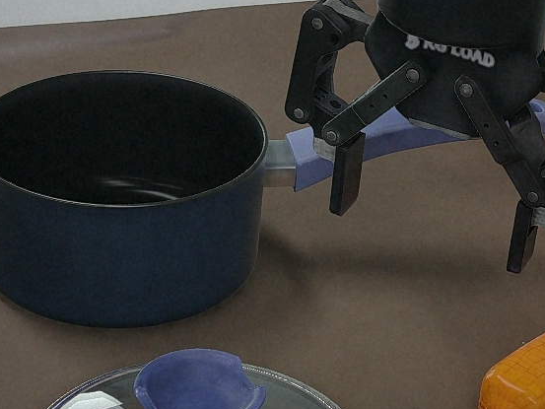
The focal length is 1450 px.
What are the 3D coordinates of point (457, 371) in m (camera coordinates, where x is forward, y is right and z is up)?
(0.789, 0.101, -0.091)

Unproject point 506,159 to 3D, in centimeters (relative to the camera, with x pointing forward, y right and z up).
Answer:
(63.3, 10.2, 2.0)

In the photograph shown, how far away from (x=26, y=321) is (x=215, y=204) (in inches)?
5.01

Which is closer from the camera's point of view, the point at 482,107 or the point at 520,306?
the point at 482,107

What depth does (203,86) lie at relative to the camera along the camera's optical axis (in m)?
0.891

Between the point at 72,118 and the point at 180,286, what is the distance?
0.167 metres

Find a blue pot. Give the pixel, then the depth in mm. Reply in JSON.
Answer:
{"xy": [115, 218], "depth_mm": 760}

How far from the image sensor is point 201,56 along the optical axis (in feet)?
3.703

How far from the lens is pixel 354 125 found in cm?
66.7

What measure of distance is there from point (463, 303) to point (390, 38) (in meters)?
0.253

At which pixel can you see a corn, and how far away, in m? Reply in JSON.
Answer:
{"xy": [535, 402], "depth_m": 0.714}

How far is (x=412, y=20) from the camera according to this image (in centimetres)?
60.2

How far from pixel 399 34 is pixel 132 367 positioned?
0.240 m

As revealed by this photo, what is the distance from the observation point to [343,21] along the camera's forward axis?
2.141 ft

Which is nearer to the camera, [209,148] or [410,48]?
[410,48]

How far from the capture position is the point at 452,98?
2.095 ft

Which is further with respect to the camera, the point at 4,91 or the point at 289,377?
the point at 4,91

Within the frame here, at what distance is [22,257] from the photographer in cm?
79.0

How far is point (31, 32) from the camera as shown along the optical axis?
115.4 cm
